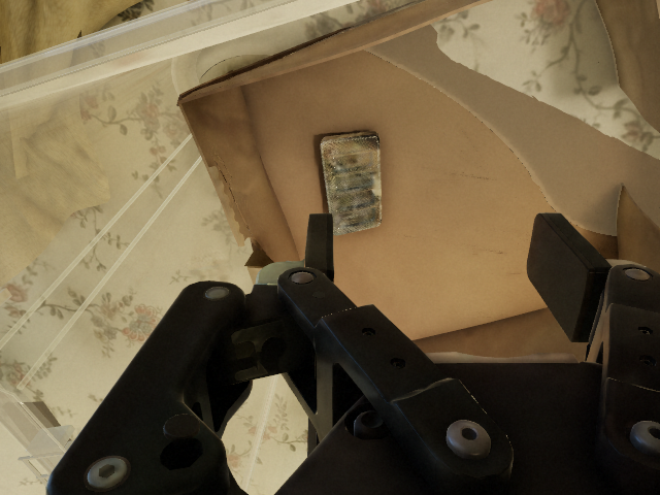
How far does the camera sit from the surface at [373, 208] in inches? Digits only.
16.8
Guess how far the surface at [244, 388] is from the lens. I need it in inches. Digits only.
4.9
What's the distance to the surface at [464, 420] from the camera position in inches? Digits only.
3.0
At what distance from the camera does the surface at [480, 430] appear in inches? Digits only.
3.0
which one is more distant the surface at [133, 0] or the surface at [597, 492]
surface at [133, 0]
